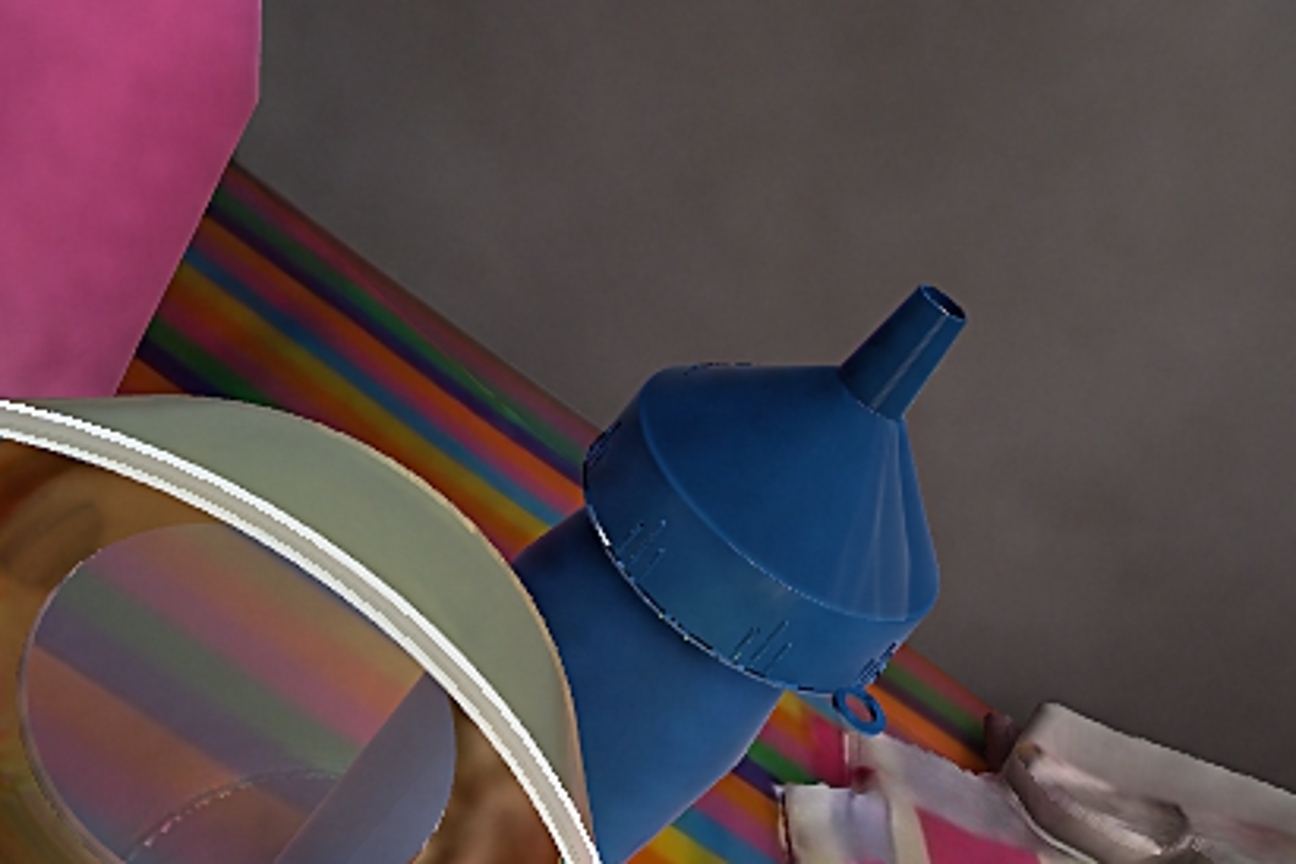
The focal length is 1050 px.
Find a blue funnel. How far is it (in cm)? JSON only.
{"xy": [761, 550], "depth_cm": 20.4}
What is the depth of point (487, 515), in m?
0.568
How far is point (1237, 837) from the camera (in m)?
0.591
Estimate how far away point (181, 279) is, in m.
0.542
